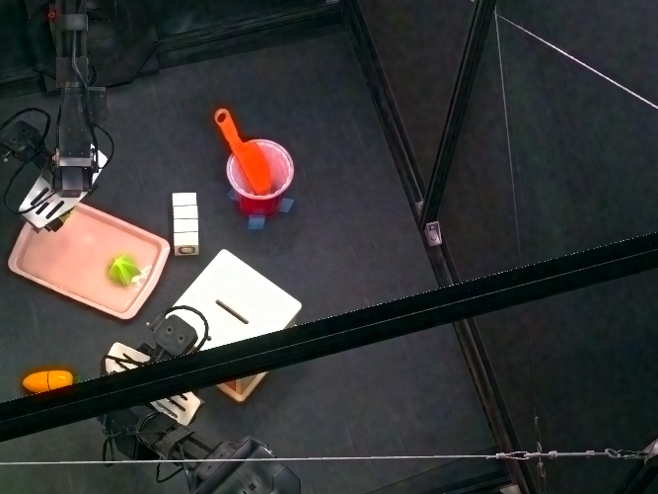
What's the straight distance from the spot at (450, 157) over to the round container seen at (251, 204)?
0.34 meters
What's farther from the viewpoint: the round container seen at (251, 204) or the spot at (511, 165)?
The round container seen at (251, 204) is the more distant one.
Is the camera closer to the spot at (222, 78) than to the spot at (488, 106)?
no
